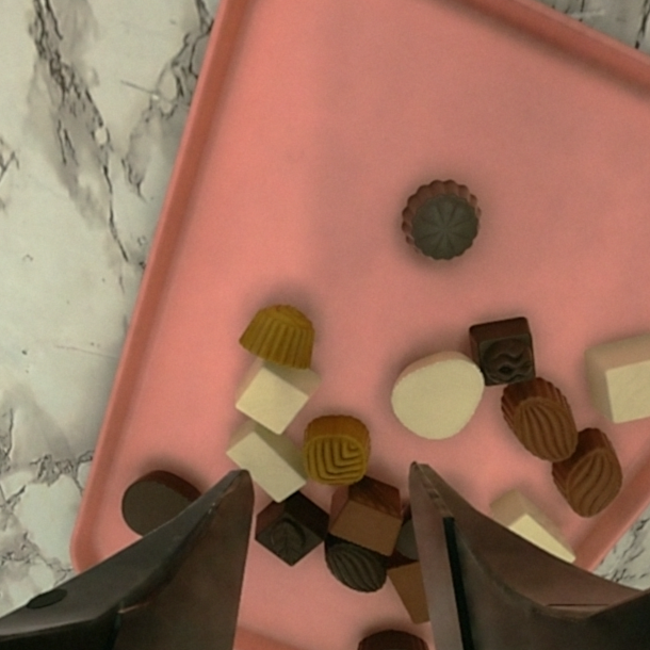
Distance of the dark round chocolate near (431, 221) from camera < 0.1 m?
Nope.
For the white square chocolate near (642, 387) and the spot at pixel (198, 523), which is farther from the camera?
The white square chocolate near (642, 387).
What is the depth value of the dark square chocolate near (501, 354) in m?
0.189 m.
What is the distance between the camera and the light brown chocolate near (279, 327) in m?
0.192 m.
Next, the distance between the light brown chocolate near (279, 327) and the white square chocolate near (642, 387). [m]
0.134 m.
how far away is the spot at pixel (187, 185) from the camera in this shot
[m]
0.194 m.
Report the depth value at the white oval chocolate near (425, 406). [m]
0.203 m.
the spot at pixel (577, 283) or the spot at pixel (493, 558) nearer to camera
The spot at pixel (493, 558).
